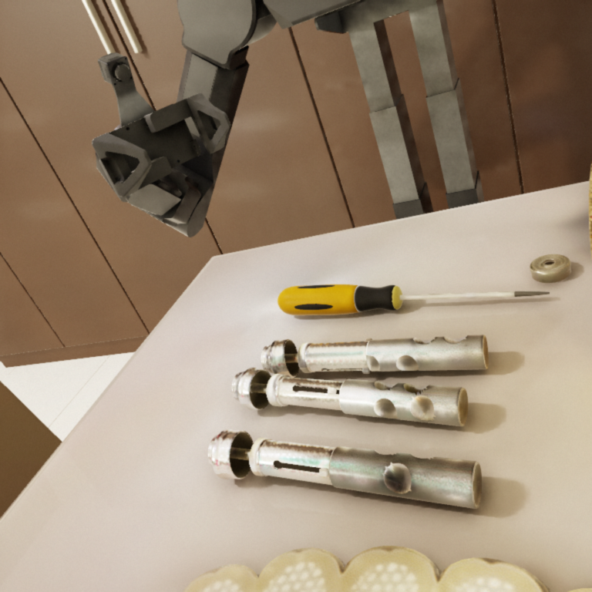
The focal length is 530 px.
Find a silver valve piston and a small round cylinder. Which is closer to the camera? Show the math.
Silver valve piston: at (298, 459), depth ~ 22.6 cm
Small round cylinder: at (541, 271), depth ~ 29.7 cm
Comparison: 22.6 < 29.7
Closer to the camera: silver valve piston
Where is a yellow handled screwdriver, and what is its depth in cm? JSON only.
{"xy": [350, 303], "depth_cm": 33.0}
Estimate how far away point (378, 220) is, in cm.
149.1
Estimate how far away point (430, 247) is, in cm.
38.0
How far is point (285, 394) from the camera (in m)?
0.271
